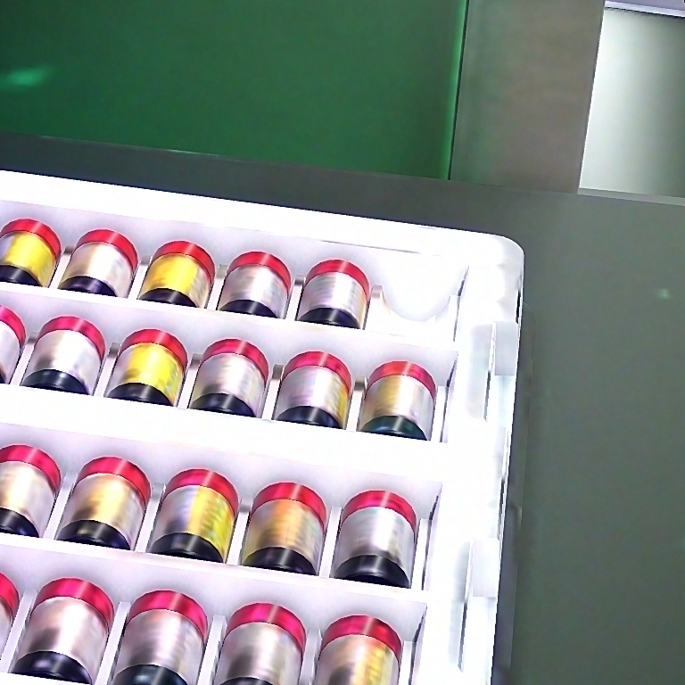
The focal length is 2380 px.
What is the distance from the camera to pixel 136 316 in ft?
2.123

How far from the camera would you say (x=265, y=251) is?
2.256 feet

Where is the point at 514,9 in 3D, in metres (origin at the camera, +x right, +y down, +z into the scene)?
(0.055, -0.107, 0.768)

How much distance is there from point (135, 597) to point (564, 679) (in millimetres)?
104

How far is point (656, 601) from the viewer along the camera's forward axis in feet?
1.963

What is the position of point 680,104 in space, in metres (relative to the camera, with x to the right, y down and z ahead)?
(0.140, -0.099, 0.990)

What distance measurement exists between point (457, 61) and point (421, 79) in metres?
0.026

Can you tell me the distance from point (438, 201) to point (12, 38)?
0.299 meters

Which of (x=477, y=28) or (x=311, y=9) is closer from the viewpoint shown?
(x=477, y=28)

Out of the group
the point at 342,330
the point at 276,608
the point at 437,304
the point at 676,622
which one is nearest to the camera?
the point at 276,608

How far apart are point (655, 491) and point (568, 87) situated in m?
0.189

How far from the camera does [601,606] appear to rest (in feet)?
1.952

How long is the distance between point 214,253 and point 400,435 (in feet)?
0.348

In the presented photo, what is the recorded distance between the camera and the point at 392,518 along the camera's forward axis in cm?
58.1

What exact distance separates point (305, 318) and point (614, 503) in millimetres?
99

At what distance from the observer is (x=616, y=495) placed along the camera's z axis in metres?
0.635

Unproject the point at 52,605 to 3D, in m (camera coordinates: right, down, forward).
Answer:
(-0.066, 0.060, 0.543)

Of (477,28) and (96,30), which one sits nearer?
(477,28)

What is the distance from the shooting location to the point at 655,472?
0.645 m

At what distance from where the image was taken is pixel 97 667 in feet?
1.768

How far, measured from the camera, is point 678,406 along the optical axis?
2.209ft

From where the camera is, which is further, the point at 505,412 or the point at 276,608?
the point at 505,412

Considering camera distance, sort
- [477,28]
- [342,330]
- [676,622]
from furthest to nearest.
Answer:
[477,28]
[342,330]
[676,622]
